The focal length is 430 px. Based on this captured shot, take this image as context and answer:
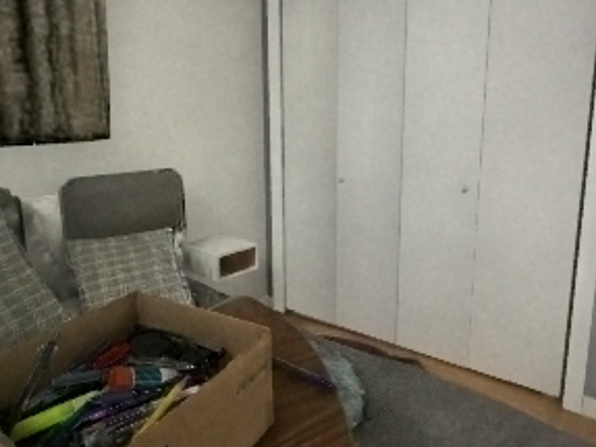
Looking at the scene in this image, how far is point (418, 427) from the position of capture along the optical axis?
1.211m

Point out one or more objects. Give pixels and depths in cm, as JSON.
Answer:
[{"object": "sunglasses", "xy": [146, 348], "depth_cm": 49.6}, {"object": "pen", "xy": [42, 358], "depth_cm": 35.3}]

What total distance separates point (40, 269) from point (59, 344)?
64.03 inches

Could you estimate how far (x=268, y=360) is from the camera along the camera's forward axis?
440mm

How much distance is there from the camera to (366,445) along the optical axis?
1.121 metres

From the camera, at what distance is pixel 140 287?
163.0 cm

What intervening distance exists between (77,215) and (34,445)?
5.065ft

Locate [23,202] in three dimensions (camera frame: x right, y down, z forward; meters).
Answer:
(-1.191, -0.088, 1.679)

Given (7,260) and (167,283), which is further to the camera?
(167,283)

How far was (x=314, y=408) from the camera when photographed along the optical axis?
495mm

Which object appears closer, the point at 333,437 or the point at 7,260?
the point at 333,437

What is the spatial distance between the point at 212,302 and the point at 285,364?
1.414 meters

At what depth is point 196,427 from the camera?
342 mm

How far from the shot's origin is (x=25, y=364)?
400mm

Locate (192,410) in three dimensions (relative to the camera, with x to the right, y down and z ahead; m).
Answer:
(-0.086, 0.145, 0.334)

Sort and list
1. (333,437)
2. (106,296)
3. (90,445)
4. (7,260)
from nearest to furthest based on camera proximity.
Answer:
(90,445) → (333,437) → (7,260) → (106,296)

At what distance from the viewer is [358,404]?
1.235m
